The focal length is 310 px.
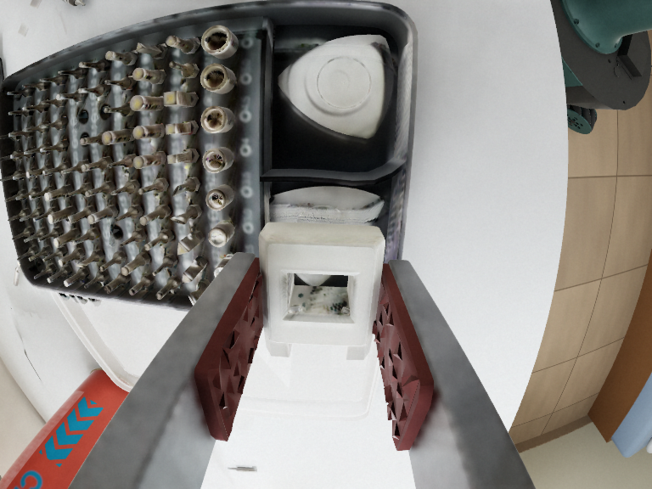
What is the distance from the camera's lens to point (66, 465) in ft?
0.318

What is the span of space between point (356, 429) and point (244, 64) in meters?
0.210

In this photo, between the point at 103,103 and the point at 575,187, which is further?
the point at 575,187

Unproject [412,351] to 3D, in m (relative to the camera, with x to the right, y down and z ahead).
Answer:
(0.012, 0.016, 0.042)

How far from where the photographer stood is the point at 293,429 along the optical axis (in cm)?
18.4

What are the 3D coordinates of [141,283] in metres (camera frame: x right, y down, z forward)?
(-0.063, 0.014, 0.093)

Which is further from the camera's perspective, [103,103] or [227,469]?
[227,469]

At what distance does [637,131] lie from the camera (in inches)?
29.21

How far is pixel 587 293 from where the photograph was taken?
998 mm

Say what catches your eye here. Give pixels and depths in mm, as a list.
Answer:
- white rectangular block [305,311]: 69 mm
- white rounded triangle [342,73]: 81 mm

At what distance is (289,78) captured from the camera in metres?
0.082

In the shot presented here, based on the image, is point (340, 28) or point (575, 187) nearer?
point (340, 28)

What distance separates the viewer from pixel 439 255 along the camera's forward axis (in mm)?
138

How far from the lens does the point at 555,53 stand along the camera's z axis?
3.95 inches

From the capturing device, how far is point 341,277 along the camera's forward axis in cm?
10.7

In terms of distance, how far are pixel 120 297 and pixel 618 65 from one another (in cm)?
104.8

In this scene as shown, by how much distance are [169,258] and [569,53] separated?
858 mm
